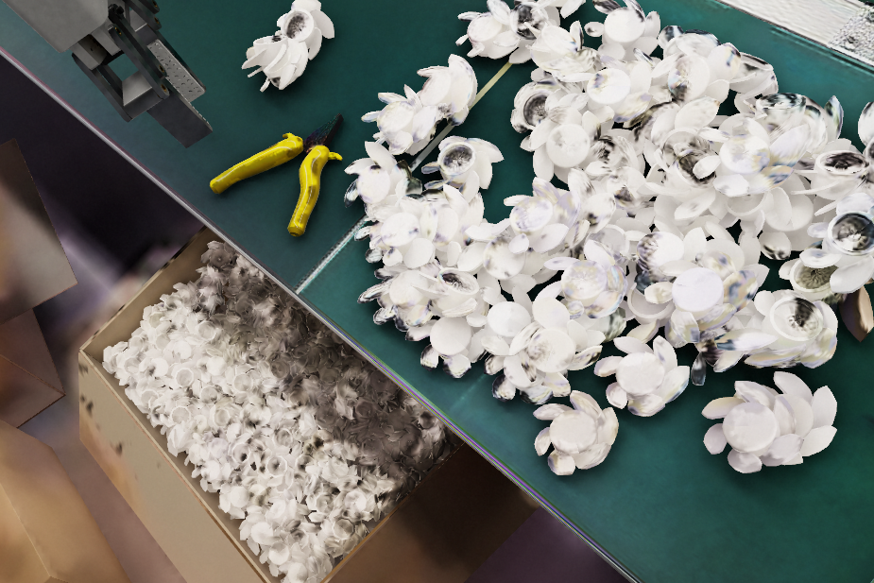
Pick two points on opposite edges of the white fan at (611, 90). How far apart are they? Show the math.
Actual span: about 3.8 cm
Opposite edges: (601, 70), (626, 121)
Apparent span = sqrt((626 - 601)^2 + (121 - 70)^2) = 57 px
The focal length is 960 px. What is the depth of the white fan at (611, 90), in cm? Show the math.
Depth = focal length * actual span / apparent span = 960 * 3.8 / 57 = 64.0 cm
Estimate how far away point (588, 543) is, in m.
0.569
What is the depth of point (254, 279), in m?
1.288
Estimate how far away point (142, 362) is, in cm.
127.9
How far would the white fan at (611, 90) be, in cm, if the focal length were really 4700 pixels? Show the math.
Depth = focal length * actual span / apparent span = 4700 * 3.8 / 57 = 313.3 cm
